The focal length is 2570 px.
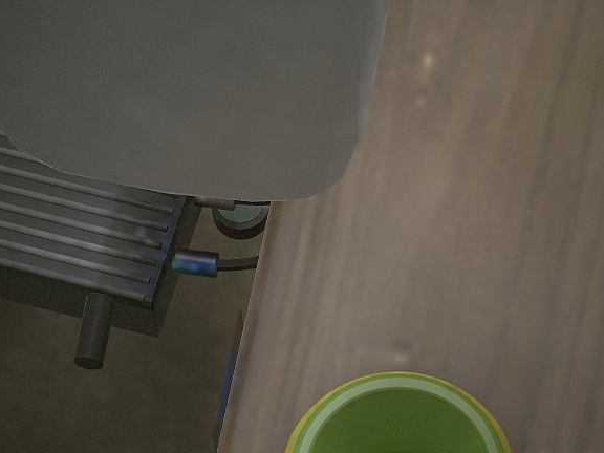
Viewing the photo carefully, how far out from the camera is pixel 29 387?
1.582m

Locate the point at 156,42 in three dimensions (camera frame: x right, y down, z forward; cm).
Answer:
(-1.4, -1.8, 24.5)

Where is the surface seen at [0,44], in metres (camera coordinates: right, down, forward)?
(-0.029, -0.018, 0.250)

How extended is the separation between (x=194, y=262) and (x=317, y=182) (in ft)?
3.142

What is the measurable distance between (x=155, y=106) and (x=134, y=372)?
133.7cm

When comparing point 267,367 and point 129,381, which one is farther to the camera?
point 129,381

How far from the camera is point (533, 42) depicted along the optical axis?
0.686 metres

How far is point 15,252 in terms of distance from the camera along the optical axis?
1219 mm

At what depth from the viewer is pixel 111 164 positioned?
26.6 cm

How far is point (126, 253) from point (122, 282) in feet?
0.047

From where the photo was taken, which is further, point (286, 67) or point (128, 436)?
point (128, 436)

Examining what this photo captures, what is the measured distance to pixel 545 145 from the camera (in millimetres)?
673

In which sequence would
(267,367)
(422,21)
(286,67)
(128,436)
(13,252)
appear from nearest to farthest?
(286,67) → (267,367) → (422,21) → (13,252) → (128,436)

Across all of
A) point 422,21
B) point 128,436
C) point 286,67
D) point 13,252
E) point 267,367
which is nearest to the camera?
point 286,67

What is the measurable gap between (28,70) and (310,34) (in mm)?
31

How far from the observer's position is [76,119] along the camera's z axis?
0.259 meters

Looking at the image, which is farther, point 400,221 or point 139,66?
point 400,221

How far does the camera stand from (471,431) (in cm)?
59.8

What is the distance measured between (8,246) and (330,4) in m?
0.992

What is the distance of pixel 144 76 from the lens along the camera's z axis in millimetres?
250

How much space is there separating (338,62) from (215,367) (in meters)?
1.347

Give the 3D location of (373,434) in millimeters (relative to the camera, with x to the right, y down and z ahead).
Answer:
(17, 50, 620)

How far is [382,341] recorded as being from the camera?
64.9 centimetres
